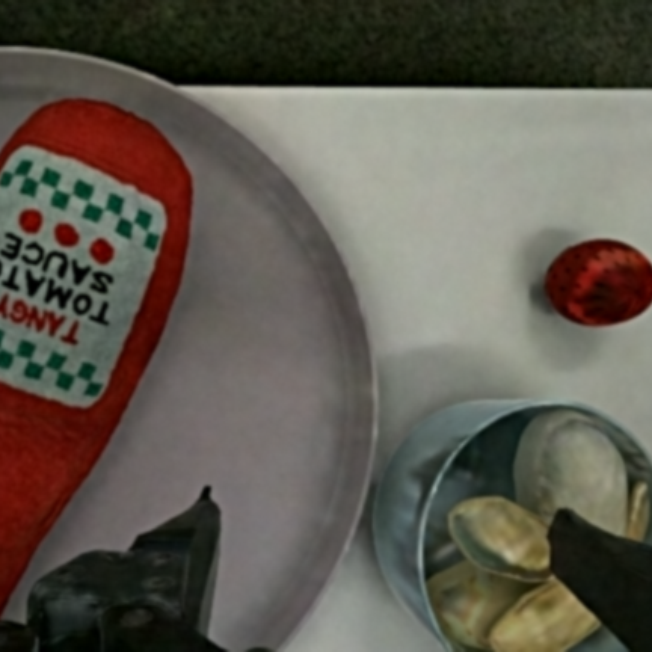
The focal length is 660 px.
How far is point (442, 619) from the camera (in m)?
0.270
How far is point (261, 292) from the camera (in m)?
0.283
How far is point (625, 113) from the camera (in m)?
0.334
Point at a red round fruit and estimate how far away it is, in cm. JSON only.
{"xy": [598, 276], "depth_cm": 28.2}
